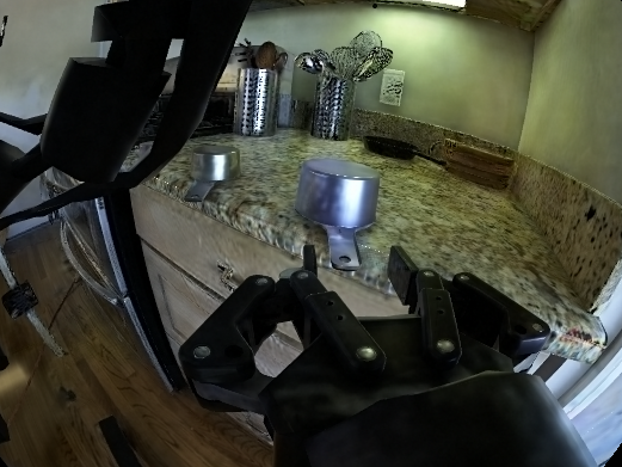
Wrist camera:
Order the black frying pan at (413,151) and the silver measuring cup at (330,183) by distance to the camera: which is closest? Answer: Pretty sure it's the silver measuring cup.
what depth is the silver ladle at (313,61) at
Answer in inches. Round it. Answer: It's about 21 inches away.
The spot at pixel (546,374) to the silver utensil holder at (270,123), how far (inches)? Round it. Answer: They're about 29 inches apart.
